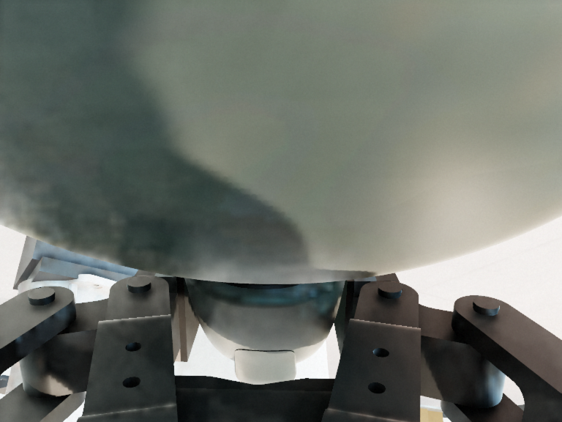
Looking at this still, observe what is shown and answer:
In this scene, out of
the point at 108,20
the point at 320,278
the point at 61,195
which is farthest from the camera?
the point at 320,278

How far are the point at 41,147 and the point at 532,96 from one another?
4.5 centimetres

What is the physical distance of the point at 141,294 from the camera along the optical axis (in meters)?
0.113

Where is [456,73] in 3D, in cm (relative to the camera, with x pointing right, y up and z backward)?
(1.4, 1.1, -4.4)

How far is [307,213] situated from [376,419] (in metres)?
0.028

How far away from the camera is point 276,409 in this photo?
0.082 meters

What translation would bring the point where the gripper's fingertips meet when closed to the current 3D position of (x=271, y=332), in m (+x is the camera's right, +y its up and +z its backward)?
(0.001, -0.010, 0.043)

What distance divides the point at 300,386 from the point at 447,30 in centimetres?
6.5

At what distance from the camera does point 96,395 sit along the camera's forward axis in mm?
75

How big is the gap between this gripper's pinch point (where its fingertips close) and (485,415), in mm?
69

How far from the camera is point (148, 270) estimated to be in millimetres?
92

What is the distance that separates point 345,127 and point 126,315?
2.85 inches

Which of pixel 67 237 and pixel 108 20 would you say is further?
pixel 67 237

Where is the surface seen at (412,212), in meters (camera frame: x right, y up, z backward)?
(0.015, 0.000, -0.063)

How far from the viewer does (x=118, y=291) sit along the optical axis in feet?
0.375

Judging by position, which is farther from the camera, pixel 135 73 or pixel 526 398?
pixel 526 398

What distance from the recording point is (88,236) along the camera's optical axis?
0.073 m

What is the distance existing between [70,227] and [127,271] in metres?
0.726

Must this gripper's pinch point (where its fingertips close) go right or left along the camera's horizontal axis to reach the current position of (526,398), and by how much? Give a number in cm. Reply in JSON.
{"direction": "right", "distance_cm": 4.4}

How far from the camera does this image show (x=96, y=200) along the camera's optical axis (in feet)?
0.200

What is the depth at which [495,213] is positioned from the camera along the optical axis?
67 millimetres

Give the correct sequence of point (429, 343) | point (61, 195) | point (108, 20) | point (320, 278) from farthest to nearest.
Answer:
point (429, 343)
point (320, 278)
point (61, 195)
point (108, 20)

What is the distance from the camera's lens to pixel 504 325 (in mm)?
104

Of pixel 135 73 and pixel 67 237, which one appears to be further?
pixel 67 237

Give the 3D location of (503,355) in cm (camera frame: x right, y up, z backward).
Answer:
(3.9, -2.5, -9.7)

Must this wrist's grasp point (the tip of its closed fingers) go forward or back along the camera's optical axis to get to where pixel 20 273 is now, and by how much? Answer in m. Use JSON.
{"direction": "forward", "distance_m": 0.616}
